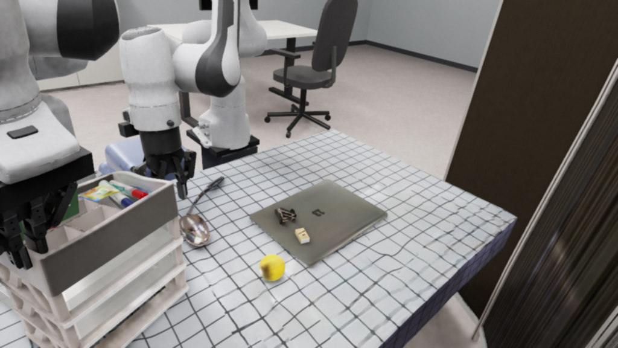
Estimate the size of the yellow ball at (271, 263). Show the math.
True size ≈ 5.3 cm
Opposite edges: (271, 253), (271, 280)
Apparent size = 280 − 253 = 27 px
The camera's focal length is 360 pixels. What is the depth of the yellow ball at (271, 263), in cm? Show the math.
Depth = focal length × true size ÷ apparent size = 360 × 5.3 ÷ 27 = 70.7 cm
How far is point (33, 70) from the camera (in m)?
0.76
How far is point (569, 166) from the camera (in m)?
1.07
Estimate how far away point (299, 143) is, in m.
1.31
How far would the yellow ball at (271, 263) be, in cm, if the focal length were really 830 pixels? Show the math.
Depth = focal length × true size ÷ apparent size = 830 × 5.3 ÷ 27 = 162.9 cm
